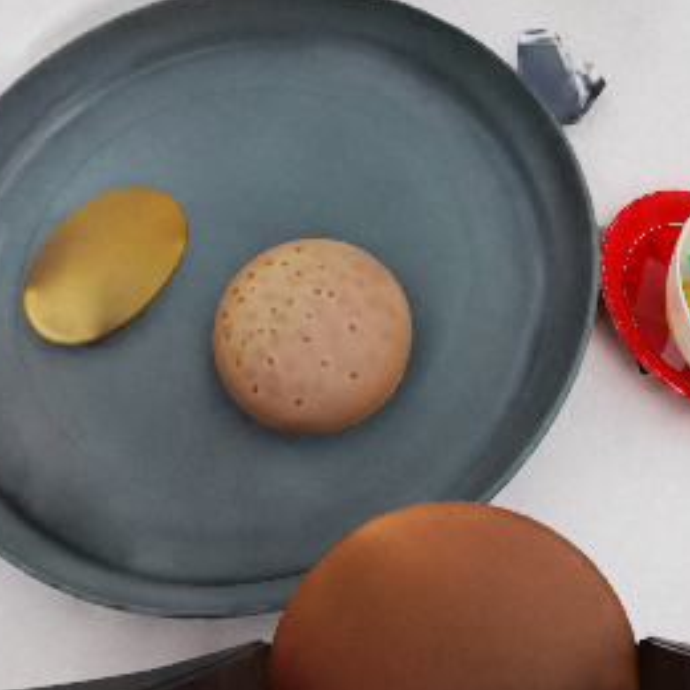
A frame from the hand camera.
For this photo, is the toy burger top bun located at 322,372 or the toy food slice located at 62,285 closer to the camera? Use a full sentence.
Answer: Comparing the toy burger top bun located at 322,372 and the toy food slice located at 62,285, the smaller distance from the camera belongs to the toy burger top bun.
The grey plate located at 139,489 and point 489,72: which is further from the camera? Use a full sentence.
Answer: Of the grey plate located at 139,489 and point 489,72, the more distant from the viewpoint is point 489,72.
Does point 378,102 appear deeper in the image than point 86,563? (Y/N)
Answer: Y
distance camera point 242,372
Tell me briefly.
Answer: The depth of point 242,372 is 195 millimetres.
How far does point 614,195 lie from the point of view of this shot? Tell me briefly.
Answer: Point 614,195 lies at roughly 248 millimetres from the camera.
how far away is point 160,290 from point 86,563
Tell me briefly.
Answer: Between point 86,563 and point 160,290, the distance is 98 millimetres.
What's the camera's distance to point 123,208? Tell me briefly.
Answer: Looking through the camera, point 123,208 is about 240 millimetres away.
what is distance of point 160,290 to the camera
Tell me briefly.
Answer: Point 160,290 appears at a camera distance of 225 millimetres.
